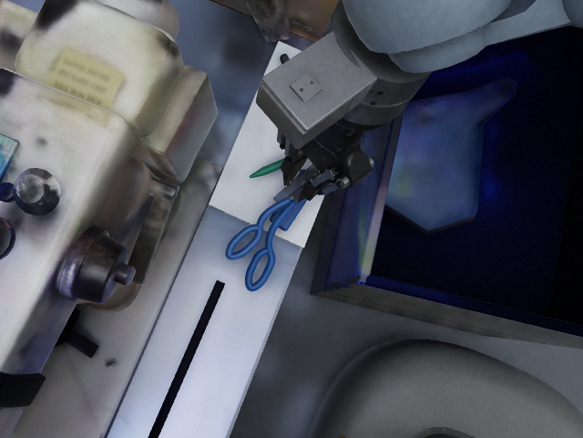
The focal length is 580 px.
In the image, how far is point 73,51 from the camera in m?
0.41

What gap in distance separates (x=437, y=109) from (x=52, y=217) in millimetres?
717

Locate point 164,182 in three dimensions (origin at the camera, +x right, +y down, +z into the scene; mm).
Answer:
(-111, -32, 506)

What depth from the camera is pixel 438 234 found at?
3.430 feet

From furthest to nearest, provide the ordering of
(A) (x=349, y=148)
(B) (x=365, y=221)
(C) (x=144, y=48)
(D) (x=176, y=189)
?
(B) (x=365, y=221), (D) (x=176, y=189), (A) (x=349, y=148), (C) (x=144, y=48)

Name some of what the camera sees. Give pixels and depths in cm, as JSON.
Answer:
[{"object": "black strip", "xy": [168, 397], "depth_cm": 58.5}, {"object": "blue handled scissors", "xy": [292, 193], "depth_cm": 59.0}, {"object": "sewing machine dial", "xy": [105, 265], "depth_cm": 40.0}]

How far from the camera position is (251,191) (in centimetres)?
61.8

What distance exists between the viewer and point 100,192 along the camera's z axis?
407 mm

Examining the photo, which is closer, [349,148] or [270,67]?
[349,148]

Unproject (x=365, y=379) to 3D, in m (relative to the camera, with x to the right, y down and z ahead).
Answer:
(0.138, 0.297, 1.072)

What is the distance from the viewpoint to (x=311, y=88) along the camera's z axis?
339 mm

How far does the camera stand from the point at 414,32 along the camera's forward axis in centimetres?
29.8

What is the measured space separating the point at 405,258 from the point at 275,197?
505 millimetres

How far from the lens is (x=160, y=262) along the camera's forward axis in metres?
0.61

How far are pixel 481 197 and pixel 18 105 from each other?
854 mm

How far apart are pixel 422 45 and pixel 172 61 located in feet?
0.65

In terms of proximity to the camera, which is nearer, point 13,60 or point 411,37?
point 411,37

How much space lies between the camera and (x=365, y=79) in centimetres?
34.9
